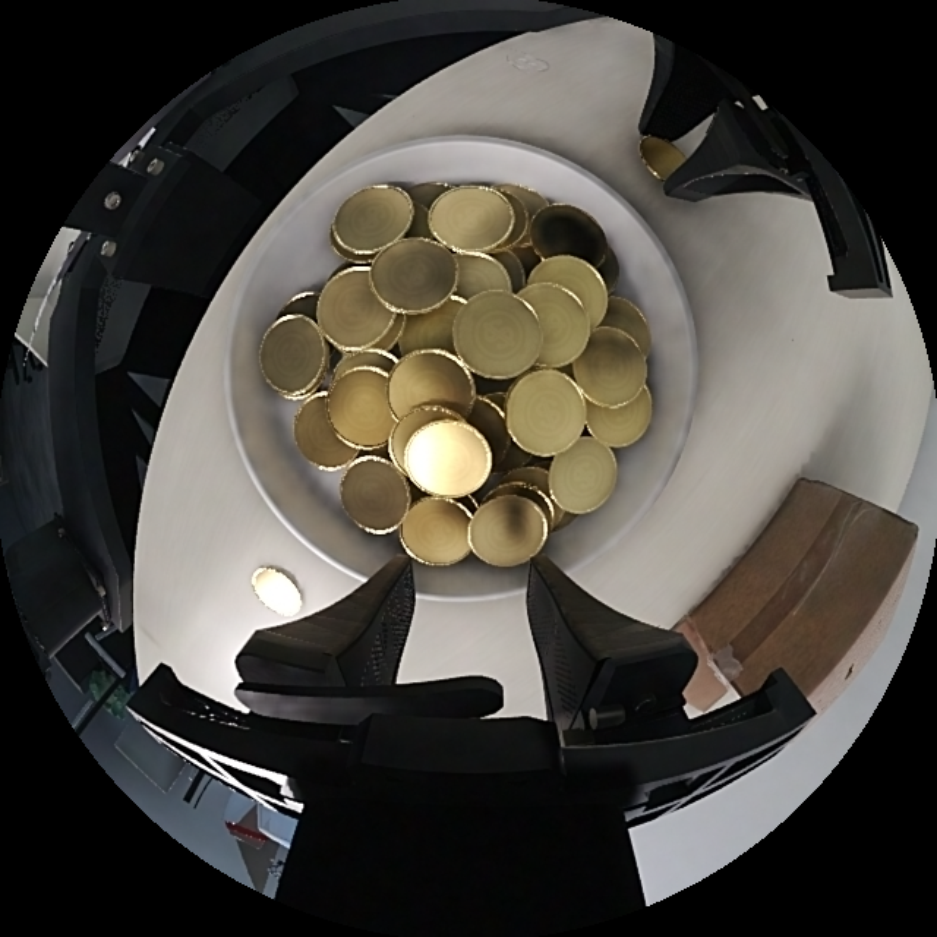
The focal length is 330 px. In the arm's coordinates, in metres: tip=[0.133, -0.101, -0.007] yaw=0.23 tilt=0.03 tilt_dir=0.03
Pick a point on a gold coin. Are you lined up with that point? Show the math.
Gold coin: at (492, 535)
Spot straight below the gripper: (470, 546)
Gap right in the picture ≈ 0.010 m
Gap up in the picture ≈ 0.007 m
Picture right, in the arm's axes = (cos(yaw), sin(yaw)) = (cos(0.23), sin(0.23)) = (0.974, 0.228)
Picture up, in the arm's axes = (-sin(yaw), cos(yaw)) = (-0.228, 0.974)
Move = gap right × picture right + gap up × picture up = 0.010 × (0.974, 0.228) + 0.007 × (-0.228, 0.974) = (0.008, 0.009) m
Goal = tip + move = (0.133, -0.101) + (0.008, 0.009) = (0.141, -0.092) m
Length of the move = √(0.008² + 0.009²) = 0.012 m
Lined up (within 0.02 m)? 0.012 < 0.02, so yes
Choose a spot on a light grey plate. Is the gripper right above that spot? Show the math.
Light grey plate: at (259, 422)
Spot straight below the gripper: (470, 546)
Gap right in the picture ≈ -0.091 m
Gap up in the picture ≈ 0.057 m
Picture right, in the arm's axes = (cos(yaw), sin(yaw)) = (cos(0.23), sin(0.23)) = (0.974, 0.228)
Picture up, in the arm's axes = (-sin(yaw), cos(yaw)) = (-0.228, 0.974)
Move = gap right × picture right + gap up × picture up = -0.091 × (0.974, 0.228) + 0.057 × (-0.228, 0.974) = (-0.102, 0.035) m
Goal = tip + move = (0.133, -0.101) + (-0.102, 0.035) = (0.031, -0.066) m
Length of the move = √((-0.102)² + 0.035²) = 0.108 m
Lined up (within 0.02 m)? 0.108 ≥ 0.02, so no
